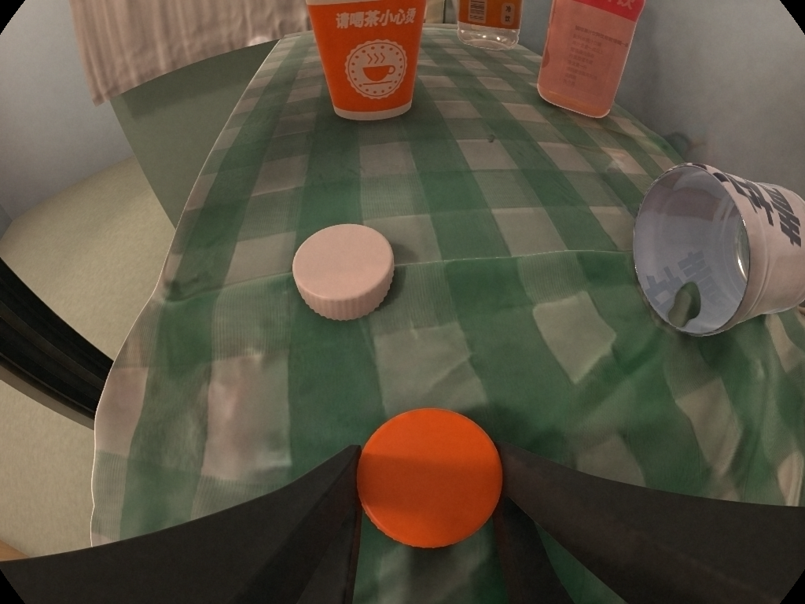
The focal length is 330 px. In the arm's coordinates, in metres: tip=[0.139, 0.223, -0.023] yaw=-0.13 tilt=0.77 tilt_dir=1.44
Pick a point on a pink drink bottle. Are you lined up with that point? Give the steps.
Pink drink bottle: pixel (597, 34)
Going straight down, the gripper lands at: (423, 470)
Gap right in the image ≈ 0.151 m
Gap up in the image ≈ 0.266 m
Image right, in the arm's axes = (cos(yaw), sin(yaw)) = (cos(-0.13), sin(-0.13)) = (0.992, -0.130)
Image up, in the arm's axes = (-sin(yaw), cos(yaw)) = (0.130, 0.992)
Move = gap right × image right + gap up × image up = 0.151 × (0.992, -0.130) + 0.266 × (0.130, 0.992) = (0.184, 0.244) m
New position = tip + move = (0.139, 0.223) + (0.184, 0.244) = (0.323, 0.467) m
Distance to move = √(0.184² + 0.244²) = 0.306 m
Lined up (within 0.02 m)? 0.306 ≥ 0.02, so no
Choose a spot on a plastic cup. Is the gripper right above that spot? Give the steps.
Plastic cup: pixel (718, 247)
Going straight down, the gripper lands at: (423, 470)
Gap right in the image ≈ 0.186 m
Gap up in the image ≈ 0.095 m
Image right, in the arm's axes = (cos(yaw), sin(yaw)) = (cos(-0.13), sin(-0.13)) = (0.992, -0.130)
Image up, in the arm's axes = (-sin(yaw), cos(yaw)) = (0.130, 0.992)
Move = gap right × image right + gap up × image up = 0.186 × (0.992, -0.130) + 0.095 × (0.130, 0.992) = (0.197, 0.070) m
New position = tip + move = (0.139, 0.223) + (0.197, 0.070) = (0.336, 0.293) m
Distance to move = √(0.197² + 0.070²) = 0.209 m
Lined up (within 0.02 m)? 0.209 ≥ 0.02, so no
